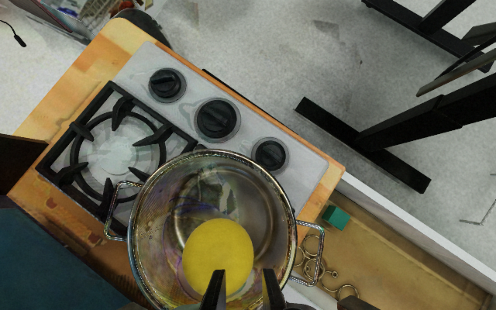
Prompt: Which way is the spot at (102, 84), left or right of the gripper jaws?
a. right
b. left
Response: b

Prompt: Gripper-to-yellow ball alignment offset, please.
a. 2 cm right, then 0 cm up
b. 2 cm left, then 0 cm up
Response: b

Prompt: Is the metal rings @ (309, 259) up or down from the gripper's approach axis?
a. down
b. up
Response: a

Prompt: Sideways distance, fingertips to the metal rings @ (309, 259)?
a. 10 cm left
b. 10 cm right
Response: b

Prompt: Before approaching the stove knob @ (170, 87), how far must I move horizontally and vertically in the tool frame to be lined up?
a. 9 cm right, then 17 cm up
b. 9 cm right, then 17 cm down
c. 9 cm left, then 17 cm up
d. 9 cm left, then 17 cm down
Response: c

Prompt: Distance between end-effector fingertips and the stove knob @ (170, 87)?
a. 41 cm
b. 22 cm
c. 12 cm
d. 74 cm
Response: b

